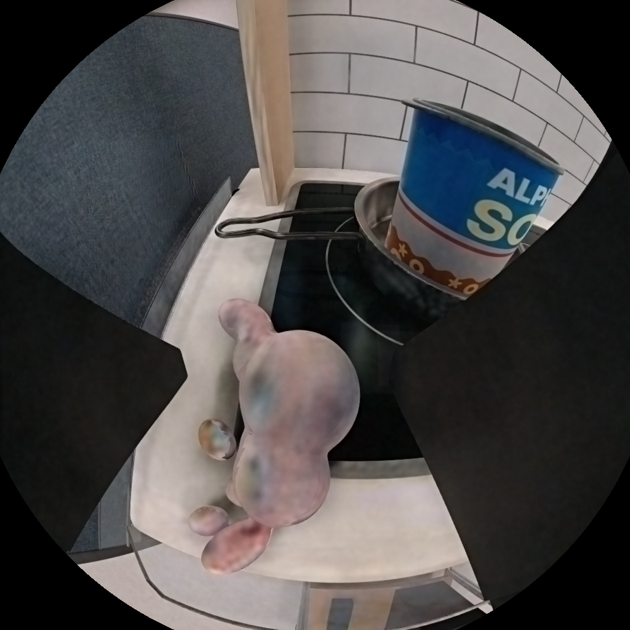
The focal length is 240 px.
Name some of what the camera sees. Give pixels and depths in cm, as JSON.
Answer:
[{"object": "pink plush toy", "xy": [290, 383], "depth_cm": 5.7}, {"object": "silver pot", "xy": [431, 298], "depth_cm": 8.4}]

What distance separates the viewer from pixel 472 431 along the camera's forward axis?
30mm

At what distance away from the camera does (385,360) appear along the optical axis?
91 millimetres

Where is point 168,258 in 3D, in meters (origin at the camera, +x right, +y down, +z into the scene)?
(-0.200, -0.078, 0.276)

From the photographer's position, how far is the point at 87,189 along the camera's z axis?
127mm

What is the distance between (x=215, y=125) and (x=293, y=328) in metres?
0.465

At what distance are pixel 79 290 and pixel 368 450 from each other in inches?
10.01

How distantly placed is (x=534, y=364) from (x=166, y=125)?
399 millimetres

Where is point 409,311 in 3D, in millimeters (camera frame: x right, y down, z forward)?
(41, -1, 98)

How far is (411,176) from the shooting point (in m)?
0.074

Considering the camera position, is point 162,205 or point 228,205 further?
point 162,205

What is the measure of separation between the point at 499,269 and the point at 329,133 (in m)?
0.175

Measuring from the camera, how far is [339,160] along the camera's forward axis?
186mm

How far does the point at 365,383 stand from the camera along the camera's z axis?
0.087 meters

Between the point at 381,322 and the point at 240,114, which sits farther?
the point at 240,114

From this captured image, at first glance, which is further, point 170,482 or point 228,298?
point 228,298

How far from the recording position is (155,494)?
6.3 centimetres

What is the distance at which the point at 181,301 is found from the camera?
114mm
